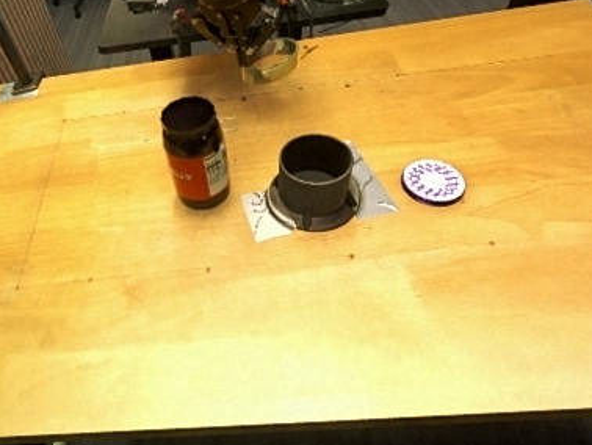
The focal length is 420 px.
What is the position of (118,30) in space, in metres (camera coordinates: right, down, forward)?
(-0.396, -0.425, 0.819)

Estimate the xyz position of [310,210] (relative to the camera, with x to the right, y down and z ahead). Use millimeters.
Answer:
(7, -17, 491)

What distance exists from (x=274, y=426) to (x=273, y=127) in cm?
37.2

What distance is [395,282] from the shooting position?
473mm

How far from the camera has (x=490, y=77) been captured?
2.218 feet

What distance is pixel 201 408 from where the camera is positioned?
38.9cm

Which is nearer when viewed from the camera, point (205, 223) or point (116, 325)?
point (116, 325)

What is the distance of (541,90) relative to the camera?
658 mm

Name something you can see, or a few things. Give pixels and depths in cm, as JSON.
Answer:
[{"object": "black holder", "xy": [317, 170], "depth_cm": 55.1}, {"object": "tape roll", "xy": [268, 49], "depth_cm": 60.8}, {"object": "dark jar", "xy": [207, 151], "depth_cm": 43.6}]

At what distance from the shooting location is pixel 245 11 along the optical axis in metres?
0.495

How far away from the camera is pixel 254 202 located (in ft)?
1.719

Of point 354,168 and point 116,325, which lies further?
point 354,168

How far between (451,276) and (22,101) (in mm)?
700

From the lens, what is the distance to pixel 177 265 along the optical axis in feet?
1.535

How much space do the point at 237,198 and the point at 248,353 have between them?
18.7 centimetres

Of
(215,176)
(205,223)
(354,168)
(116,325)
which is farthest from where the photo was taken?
(354,168)

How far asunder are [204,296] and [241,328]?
51 mm

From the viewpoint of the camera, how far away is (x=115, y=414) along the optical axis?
0.378 m
